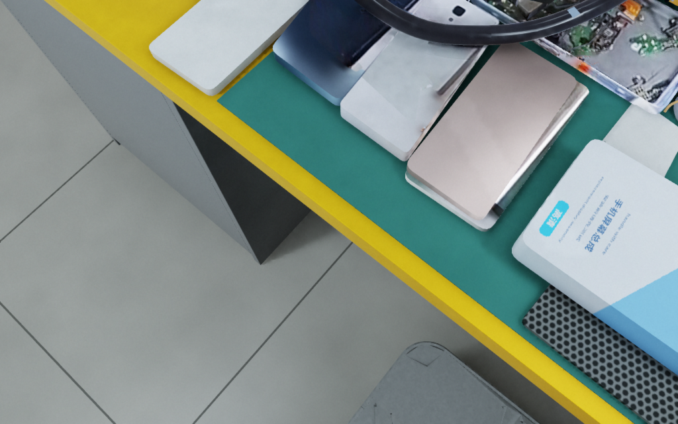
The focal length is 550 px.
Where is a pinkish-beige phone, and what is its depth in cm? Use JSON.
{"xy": [492, 133], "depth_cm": 41.6}
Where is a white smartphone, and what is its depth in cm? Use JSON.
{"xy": [402, 84], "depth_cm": 43.3}
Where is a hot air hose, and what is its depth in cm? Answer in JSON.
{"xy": [552, 24], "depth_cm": 43.0}
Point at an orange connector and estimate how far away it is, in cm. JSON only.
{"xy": [630, 4], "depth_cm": 46.8}
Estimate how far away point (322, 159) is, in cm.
42.6
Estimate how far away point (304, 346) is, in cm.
110.2
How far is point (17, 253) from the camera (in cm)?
119.4
